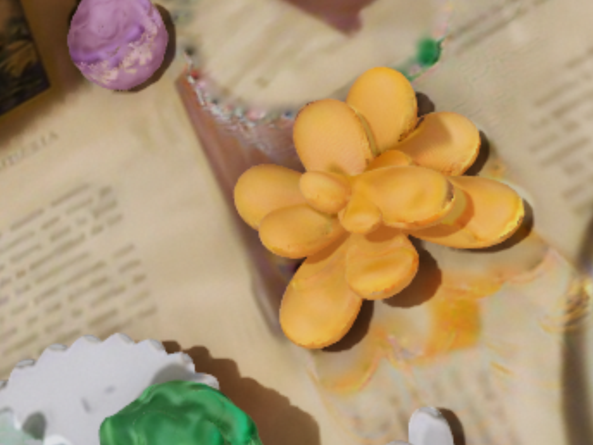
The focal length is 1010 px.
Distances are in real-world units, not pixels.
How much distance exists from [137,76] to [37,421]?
89 millimetres

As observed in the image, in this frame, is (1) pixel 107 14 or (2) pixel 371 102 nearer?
(2) pixel 371 102

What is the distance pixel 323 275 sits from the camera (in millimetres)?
206

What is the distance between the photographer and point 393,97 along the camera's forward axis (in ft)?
0.69

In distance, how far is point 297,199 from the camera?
0.21 metres

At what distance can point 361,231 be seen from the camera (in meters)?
0.19

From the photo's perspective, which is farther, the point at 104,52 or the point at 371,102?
the point at 104,52

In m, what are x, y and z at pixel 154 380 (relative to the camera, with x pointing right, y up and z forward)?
(-0.028, -0.031, 0.195)

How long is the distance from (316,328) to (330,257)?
0.058 ft

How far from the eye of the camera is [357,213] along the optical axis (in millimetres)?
194

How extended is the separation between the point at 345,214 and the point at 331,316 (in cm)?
2.0

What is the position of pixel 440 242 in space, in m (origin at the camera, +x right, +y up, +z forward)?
(0.029, -0.004, 0.206)

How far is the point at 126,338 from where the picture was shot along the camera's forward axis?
20.0 cm

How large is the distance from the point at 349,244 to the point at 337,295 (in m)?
0.01

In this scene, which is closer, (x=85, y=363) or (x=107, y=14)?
(x=85, y=363)

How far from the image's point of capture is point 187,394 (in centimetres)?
17.9

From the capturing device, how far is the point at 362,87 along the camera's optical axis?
212mm
